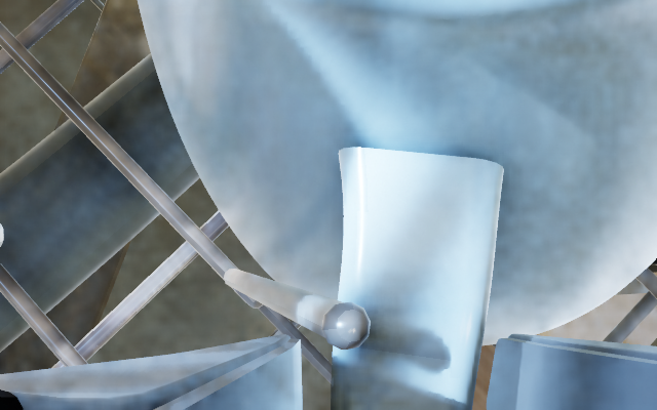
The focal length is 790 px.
**For this image, determine the depth of the surface at x=643, y=212. No need to be exact. Say it as you would aloud.**
nine centimetres

**Nearer to camera: the surface at x=22, y=237, or the surface at x=410, y=197?**
the surface at x=410, y=197

**From the camera's point of view, is the surface at x=406, y=153 more than 10 centimetres away? (Y/N)**
N

**What is the distance between the camera and the surface at x=448, y=178? No need to be exact. Say it as you would aloud.**
seven centimetres

